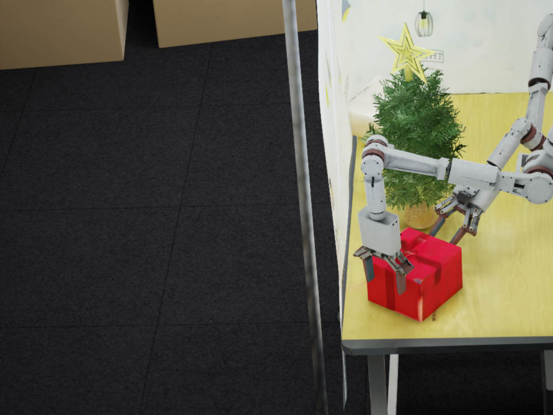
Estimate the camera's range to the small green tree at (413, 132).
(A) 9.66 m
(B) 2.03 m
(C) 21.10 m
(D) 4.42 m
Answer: D
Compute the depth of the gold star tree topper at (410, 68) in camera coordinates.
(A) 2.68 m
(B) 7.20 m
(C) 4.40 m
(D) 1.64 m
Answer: C
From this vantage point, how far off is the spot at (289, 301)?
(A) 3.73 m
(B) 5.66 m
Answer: B
